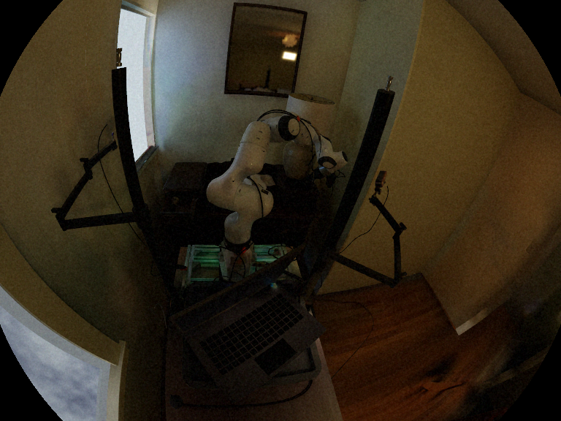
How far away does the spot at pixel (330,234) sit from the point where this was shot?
24.0 in
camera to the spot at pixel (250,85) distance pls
46.6 in
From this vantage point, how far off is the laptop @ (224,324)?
20.5 in
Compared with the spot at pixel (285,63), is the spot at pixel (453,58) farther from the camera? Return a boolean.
false
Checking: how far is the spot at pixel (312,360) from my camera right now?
19.6 in
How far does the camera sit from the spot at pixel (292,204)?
54.2 in
